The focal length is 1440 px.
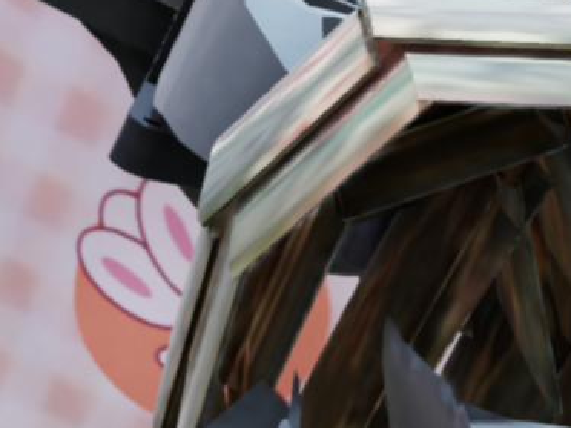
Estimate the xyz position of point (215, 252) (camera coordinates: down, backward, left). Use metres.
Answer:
(0.003, -0.124, 0.006)

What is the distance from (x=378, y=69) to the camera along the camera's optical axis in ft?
0.404

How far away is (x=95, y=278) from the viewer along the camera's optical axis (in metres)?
0.713

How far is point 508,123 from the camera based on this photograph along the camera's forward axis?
0.120 m

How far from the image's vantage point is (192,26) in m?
0.183

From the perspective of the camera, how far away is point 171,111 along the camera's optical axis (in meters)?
0.172

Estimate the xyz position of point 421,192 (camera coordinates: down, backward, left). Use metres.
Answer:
(-0.002, -0.113, -0.011)

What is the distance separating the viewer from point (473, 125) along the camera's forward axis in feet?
0.406

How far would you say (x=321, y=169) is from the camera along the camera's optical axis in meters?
0.110

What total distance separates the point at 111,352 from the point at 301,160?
0.609 metres

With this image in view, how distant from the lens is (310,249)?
0.121 metres

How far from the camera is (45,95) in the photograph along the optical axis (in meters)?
0.674

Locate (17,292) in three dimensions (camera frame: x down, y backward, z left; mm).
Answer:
(38, -697, 131)
